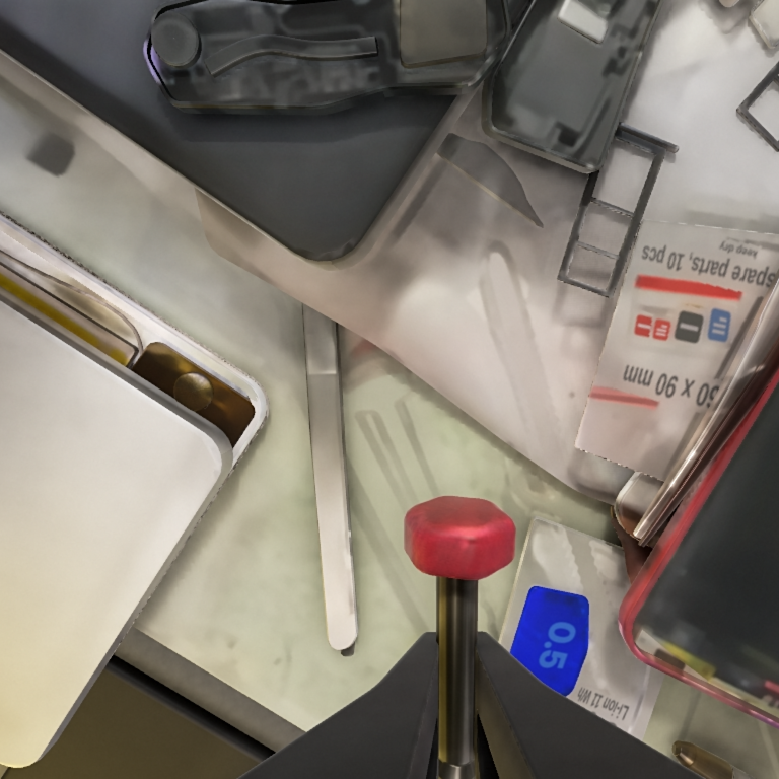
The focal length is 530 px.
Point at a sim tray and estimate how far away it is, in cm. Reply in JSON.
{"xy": [646, 144], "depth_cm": 12.4}
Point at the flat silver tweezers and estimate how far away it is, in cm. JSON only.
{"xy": [330, 519], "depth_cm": 15.2}
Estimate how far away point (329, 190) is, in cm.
11.2
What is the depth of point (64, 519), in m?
0.143
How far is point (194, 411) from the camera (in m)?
0.145
